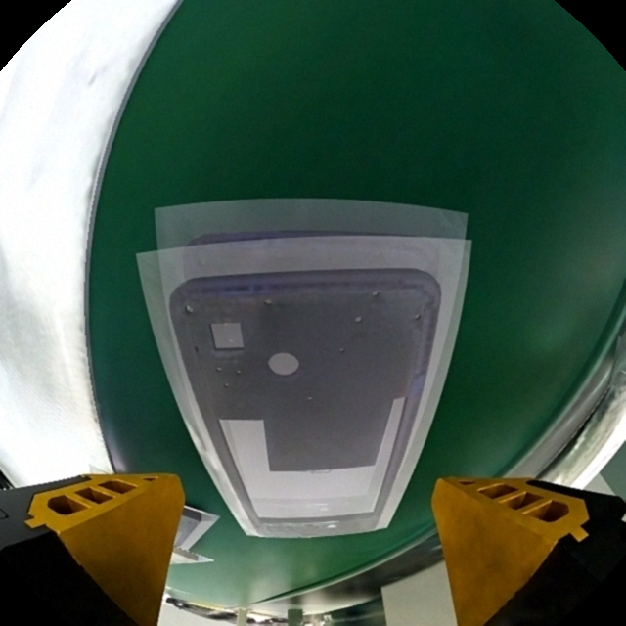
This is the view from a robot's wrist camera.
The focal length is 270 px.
Which one's nearer, pixel [496, 343] or pixel [193, 154]?

Pixel [193, 154].

Give the 3D distance separating pixel [165, 146] and pixel [406, 157].

7.2cm.

Pixel [588, 176] is how far from the camera?

6.6cm.

